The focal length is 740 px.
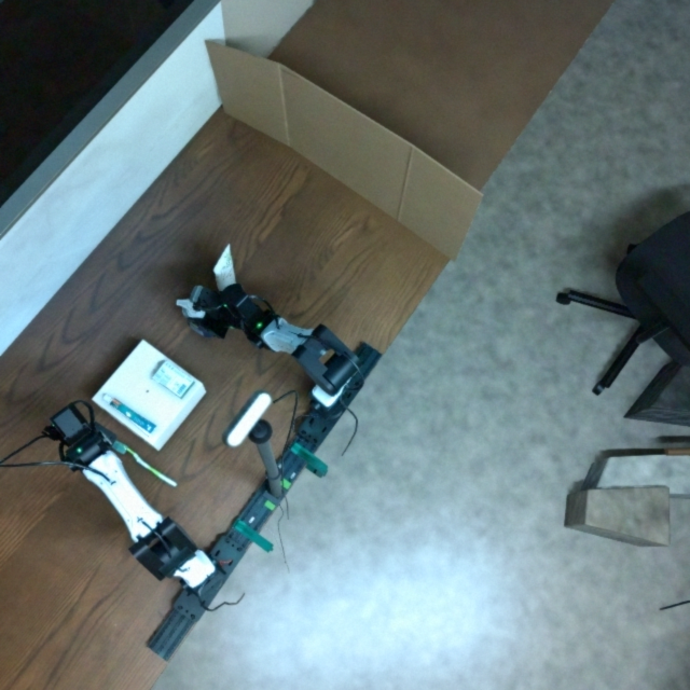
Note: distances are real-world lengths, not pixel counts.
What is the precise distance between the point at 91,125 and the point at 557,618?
2125 mm

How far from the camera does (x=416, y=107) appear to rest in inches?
86.57

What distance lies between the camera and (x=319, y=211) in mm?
2079

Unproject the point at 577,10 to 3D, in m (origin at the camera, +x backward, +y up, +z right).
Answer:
(-2.346, 1.062, 0.737)

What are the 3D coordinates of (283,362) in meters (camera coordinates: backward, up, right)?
(-1.949, -0.047, -0.163)

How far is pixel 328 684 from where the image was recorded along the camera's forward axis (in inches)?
95.38

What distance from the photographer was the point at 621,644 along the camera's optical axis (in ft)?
8.309

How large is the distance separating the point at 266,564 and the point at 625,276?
1524 mm

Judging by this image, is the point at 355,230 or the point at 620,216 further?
the point at 620,216

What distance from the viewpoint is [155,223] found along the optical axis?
2.029m

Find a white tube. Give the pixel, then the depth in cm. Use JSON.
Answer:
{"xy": [223, 278], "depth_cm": 185.6}

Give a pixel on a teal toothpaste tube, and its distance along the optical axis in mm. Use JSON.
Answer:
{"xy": [146, 425], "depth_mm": 1769}

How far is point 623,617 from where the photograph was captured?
2558 mm

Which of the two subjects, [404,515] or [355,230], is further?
[404,515]

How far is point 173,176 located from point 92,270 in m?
0.348

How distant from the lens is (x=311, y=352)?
1531 millimetres

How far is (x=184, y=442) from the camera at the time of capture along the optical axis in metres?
1.870

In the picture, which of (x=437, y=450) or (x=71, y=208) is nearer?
(x=71, y=208)

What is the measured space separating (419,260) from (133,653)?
1234mm
